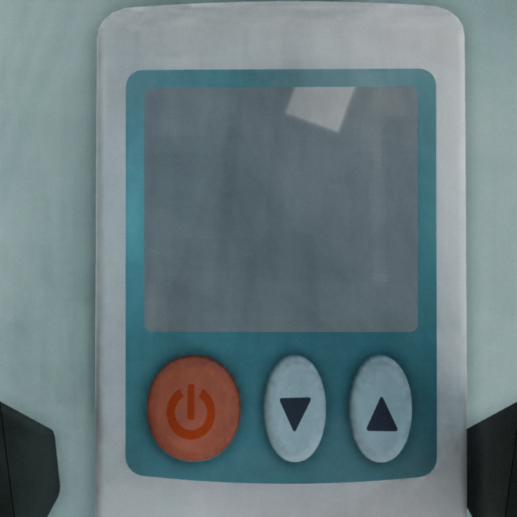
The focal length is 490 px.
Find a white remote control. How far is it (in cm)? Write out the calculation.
Pixel: (326, 373)
Opposite edges: (95, 259), (466, 259)
Size in the image = 466 - 95 = 371 px
Actual size: about 5.6 cm
Distance from the camera = focal length * actual size / size in the image = 490 * 5.6 / 371 = 7.4 cm
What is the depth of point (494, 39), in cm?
9.5
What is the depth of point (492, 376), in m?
0.094
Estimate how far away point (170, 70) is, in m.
0.074
